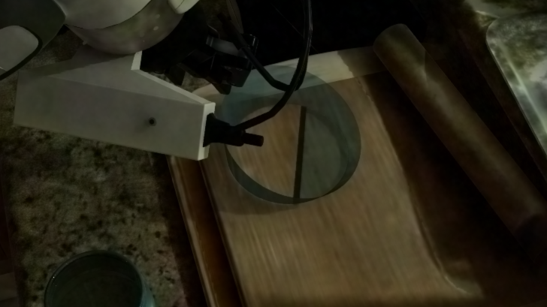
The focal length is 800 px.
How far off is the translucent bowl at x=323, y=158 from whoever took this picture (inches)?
30.4 inches.
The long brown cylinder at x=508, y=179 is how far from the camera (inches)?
28.0 inches.
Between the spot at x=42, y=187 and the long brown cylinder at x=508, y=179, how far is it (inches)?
17.5 inches.
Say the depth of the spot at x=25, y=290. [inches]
28.4 inches.
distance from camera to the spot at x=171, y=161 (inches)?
31.0 inches.
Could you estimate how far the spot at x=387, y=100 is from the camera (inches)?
32.1 inches.
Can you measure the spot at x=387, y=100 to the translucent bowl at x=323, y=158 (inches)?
3.9 inches.
